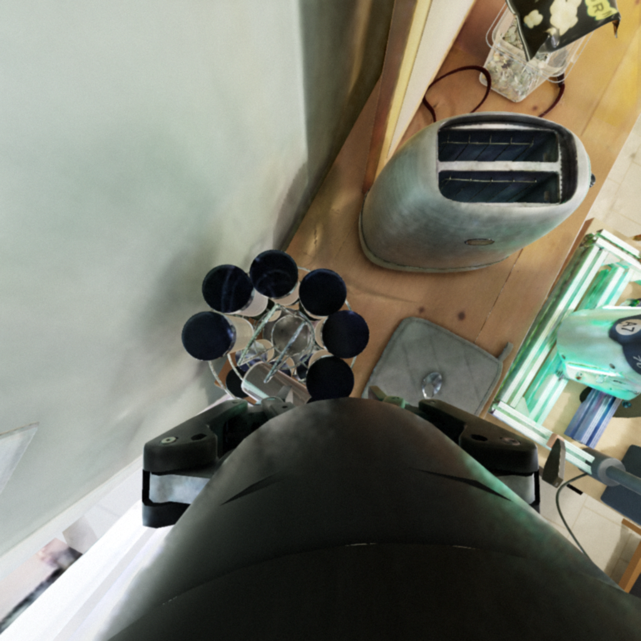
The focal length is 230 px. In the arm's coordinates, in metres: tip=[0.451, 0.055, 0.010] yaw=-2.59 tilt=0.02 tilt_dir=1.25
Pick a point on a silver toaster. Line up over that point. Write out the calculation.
Silver toaster: at (489, 196)
Spot straight below the gripper: (329, 389)
Offset right in the picture ≈ 0.234 m
Offset up in the picture ≈ 0.246 m
Picture right, in the arm's axes = (cos(yaw), sin(yaw)) = (cos(-2.59), sin(-2.59)) = (-0.852, -0.524)
Picture up, in the arm's axes = (-sin(yaw), cos(yaw)) = (0.524, -0.852)
Move = offset right · picture right + offset up · picture up = 0.234 · (-0.852, -0.524) + 0.246 · (0.524, -0.852) = (-0.070, -0.332) m
Goal = tip + move = (0.451, 0.055) + (-0.070, -0.332) = (0.381, -0.277) m
Length of the move = √((-0.070)² + (-0.332)²) = 0.339 m
Lined up before moving (within 0.02 m)? 0.339 ≥ 0.02, so no
